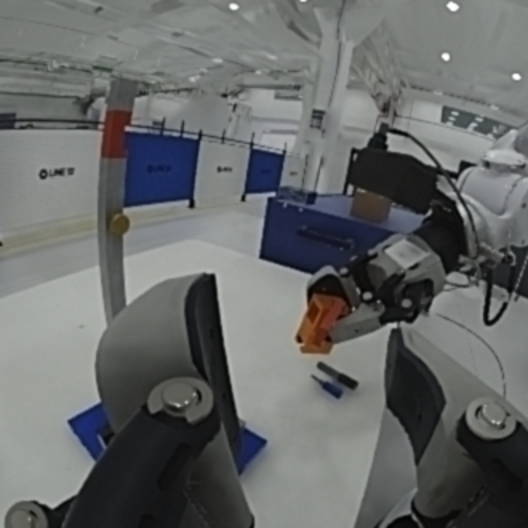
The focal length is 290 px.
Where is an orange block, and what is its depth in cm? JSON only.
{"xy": [309, 332], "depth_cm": 24.7}
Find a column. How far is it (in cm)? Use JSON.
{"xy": [112, 272], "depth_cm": 16.5}
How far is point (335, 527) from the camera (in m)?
0.156
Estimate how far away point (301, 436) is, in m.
0.252
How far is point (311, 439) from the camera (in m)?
0.250
